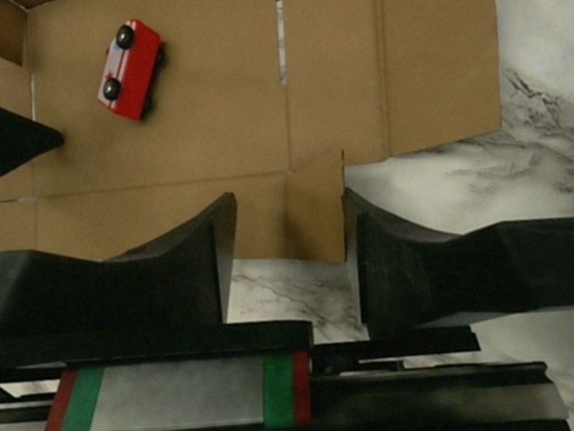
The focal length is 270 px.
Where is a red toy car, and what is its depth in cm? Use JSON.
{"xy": [135, 42], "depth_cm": 19.0}
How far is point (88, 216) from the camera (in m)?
0.236
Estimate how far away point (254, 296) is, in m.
0.194
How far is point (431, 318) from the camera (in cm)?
6.4
